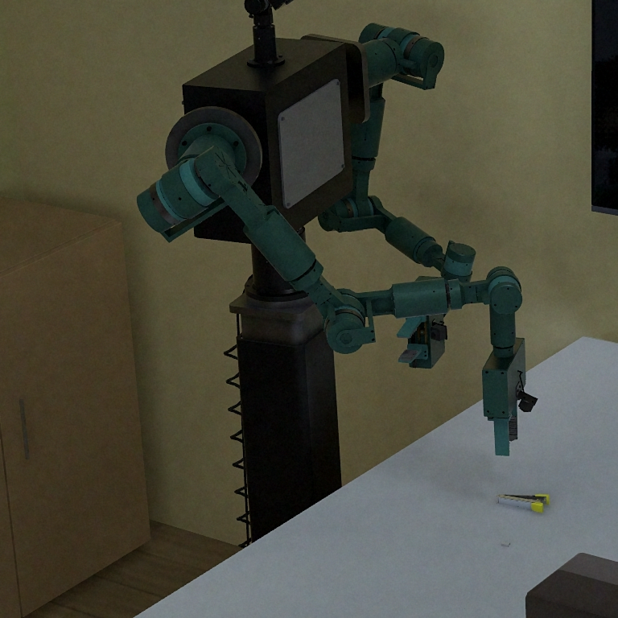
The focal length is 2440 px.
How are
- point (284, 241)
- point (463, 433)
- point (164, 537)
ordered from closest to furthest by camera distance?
point (284, 241) → point (463, 433) → point (164, 537)

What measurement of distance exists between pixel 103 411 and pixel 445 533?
154.9 cm

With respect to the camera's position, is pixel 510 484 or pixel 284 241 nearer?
pixel 284 241

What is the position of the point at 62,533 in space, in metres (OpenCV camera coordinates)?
(-0.559, 0.508, 5.538)

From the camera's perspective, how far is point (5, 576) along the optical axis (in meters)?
5.406

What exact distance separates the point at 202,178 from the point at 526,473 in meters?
0.900

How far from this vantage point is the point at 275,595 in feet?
13.245

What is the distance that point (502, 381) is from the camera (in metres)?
4.143

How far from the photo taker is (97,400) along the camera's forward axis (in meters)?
5.556

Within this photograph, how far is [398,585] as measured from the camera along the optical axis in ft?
13.264

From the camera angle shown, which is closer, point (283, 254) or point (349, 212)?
point (283, 254)

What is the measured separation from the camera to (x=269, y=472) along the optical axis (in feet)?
14.950

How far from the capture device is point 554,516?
4.246 m

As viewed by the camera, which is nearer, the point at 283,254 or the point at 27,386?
the point at 283,254

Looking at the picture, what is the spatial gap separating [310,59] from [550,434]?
843 mm

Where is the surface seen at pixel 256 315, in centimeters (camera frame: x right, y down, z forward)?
(-9.6, 1.1, 443.9)

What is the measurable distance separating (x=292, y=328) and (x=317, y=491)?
0.332 meters

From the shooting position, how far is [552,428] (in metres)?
4.588

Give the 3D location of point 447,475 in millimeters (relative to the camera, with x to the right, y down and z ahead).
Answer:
(250, 302, 4423)

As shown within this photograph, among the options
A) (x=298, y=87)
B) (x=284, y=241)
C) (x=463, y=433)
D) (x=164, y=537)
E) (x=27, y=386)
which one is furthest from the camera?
(x=164, y=537)

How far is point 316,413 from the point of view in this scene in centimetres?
451.5

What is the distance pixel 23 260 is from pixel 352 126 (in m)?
0.925

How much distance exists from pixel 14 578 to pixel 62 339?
1.779 feet
